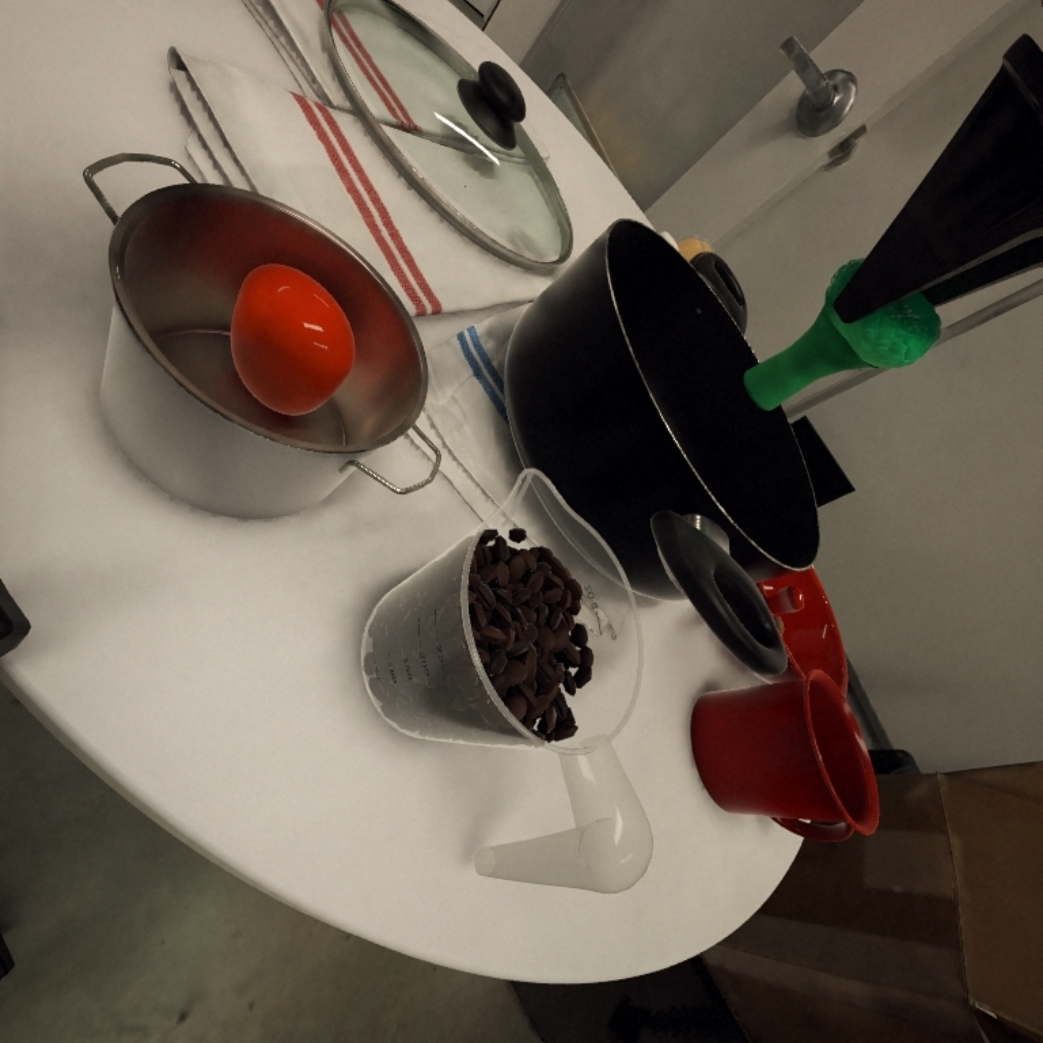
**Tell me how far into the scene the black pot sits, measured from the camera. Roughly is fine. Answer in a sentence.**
Its depth is about 21cm.

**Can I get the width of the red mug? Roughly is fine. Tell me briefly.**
The red mug: about 11cm.

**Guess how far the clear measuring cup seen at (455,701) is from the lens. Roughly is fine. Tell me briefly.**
Roughly 14cm from the viewpoint.

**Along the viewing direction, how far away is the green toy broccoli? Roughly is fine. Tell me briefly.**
Depth: 23cm.

